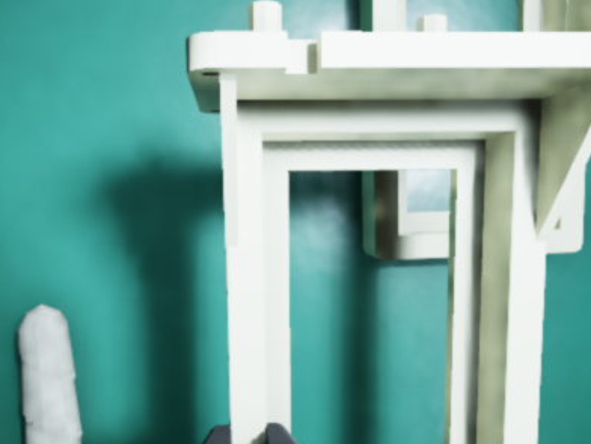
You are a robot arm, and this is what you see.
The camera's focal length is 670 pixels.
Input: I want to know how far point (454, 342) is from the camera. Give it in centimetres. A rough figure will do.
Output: Close to 12cm.
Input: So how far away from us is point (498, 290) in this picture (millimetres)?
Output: Close to 115mm.
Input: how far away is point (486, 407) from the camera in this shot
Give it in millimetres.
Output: Roughly 119mm from the viewpoint.
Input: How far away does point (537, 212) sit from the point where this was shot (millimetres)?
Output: 110mm from the camera.
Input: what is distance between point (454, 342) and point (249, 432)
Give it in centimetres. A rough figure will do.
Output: I get 4cm.
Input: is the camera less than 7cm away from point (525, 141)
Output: no
